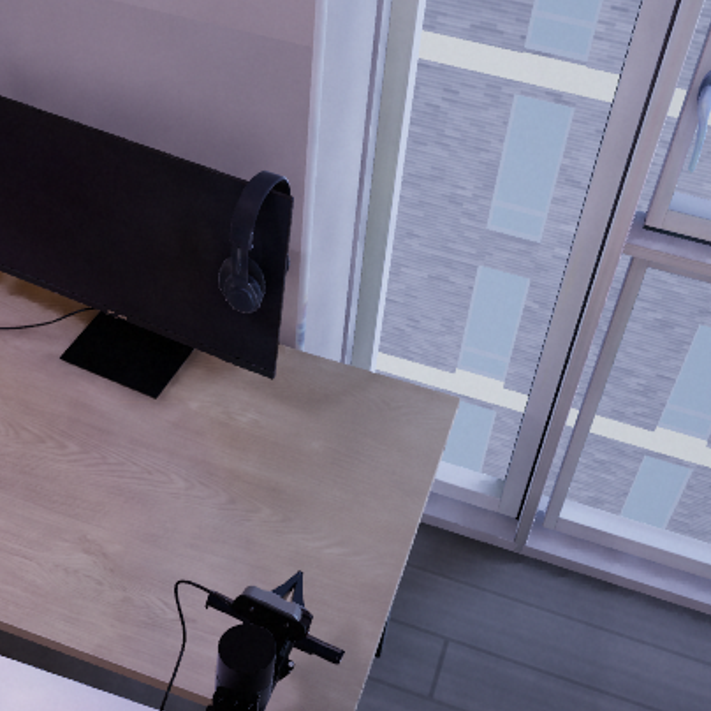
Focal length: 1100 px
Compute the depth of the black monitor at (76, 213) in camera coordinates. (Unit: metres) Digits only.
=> 1.57
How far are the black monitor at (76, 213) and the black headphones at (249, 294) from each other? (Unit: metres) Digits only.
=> 0.30
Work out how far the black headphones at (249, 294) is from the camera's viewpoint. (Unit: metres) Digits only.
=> 1.47
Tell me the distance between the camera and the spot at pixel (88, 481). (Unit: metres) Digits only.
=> 1.58
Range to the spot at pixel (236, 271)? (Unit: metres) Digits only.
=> 1.44
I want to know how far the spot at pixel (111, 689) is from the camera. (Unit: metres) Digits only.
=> 2.16
